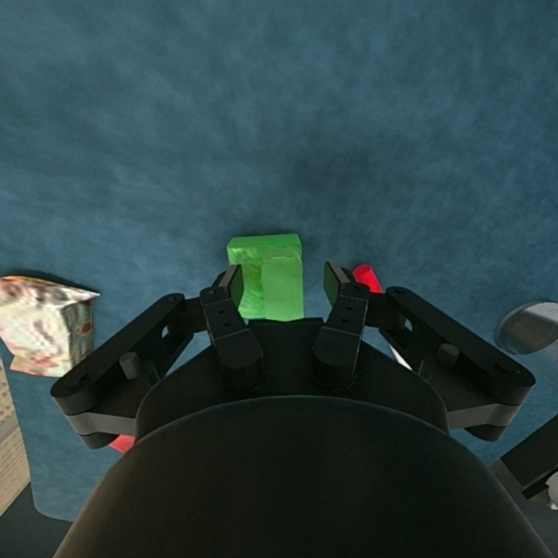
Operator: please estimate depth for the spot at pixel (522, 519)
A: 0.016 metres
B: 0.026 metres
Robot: B
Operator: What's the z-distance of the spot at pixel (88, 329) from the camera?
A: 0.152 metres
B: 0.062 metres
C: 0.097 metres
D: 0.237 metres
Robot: D
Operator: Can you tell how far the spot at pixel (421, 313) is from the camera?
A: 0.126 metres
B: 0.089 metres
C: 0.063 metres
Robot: B
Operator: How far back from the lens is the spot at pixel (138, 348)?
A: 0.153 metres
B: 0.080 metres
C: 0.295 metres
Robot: B
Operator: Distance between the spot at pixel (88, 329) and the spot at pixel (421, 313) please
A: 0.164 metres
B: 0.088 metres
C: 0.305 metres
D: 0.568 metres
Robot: C
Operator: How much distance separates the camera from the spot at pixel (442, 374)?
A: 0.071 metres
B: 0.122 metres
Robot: A
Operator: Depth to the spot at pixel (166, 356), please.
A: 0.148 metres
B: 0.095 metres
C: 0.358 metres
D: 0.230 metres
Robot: B
